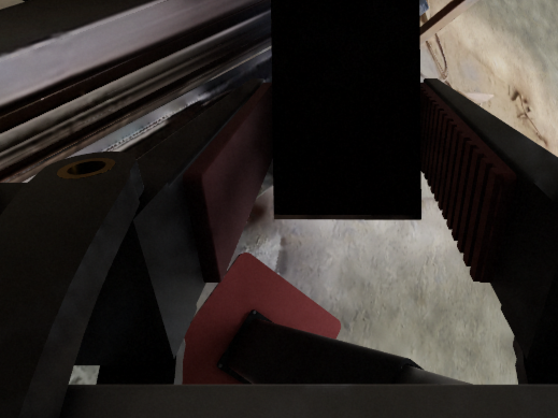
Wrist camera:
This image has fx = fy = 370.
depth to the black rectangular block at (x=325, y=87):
4 inches
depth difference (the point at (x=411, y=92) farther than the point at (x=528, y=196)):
2 inches
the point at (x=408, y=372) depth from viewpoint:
23 inches
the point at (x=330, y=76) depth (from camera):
4 inches
